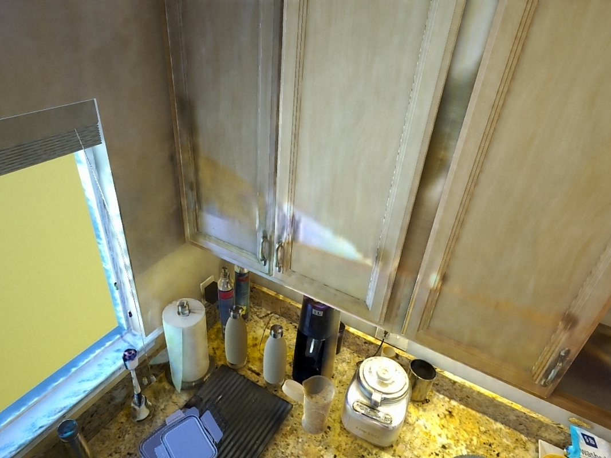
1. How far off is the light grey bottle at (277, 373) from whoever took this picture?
approx. 4.6 feet
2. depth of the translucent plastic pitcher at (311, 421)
approx. 4.2 feet
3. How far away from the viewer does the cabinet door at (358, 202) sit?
approx. 3.1 feet
